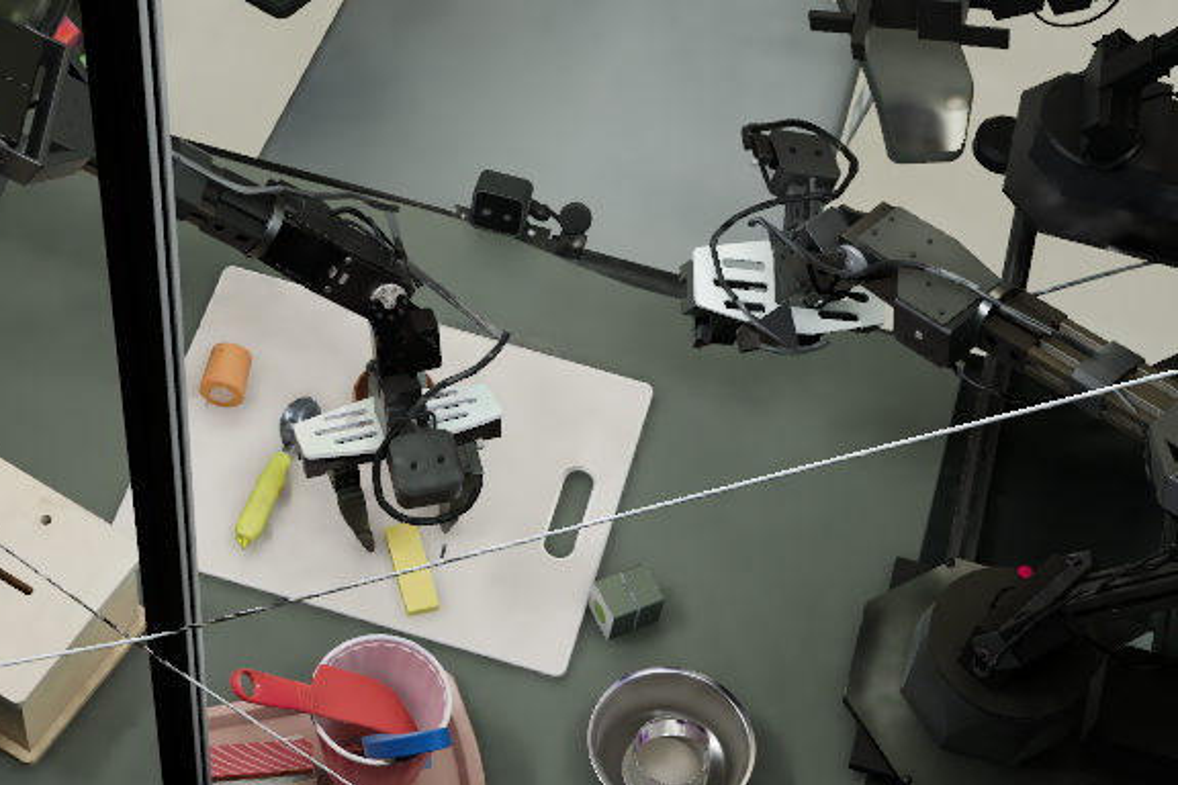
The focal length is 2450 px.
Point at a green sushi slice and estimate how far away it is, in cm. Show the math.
Position in the image: (608, 595)
Endpoints: (599, 580), (625, 633)
Apparent size = √((625 - 599)² + (633 - 580)²) = 59 px
Real size ≈ 4.7 cm
Distance from the camera = focal length · real size / apparent size = 2450 · 4.7 / 59 = 195.2 cm
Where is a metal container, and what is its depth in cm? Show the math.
Position in the image: (610, 714)
Endpoints: (599, 780), (744, 707)
Apparent size = √((744 - 599)² + (780 - 707)²) = 162 px
Real size ≈ 12.3 cm
Distance from the camera = focal length · real size / apparent size = 2450 · 12.3 / 162 = 186.0 cm
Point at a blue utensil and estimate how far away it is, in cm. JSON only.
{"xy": [391, 749], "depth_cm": 164.9}
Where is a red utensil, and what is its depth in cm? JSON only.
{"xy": [332, 704], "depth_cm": 168.6}
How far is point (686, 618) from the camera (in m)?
1.870
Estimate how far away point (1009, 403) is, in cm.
199.8
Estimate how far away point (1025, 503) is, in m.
1.949
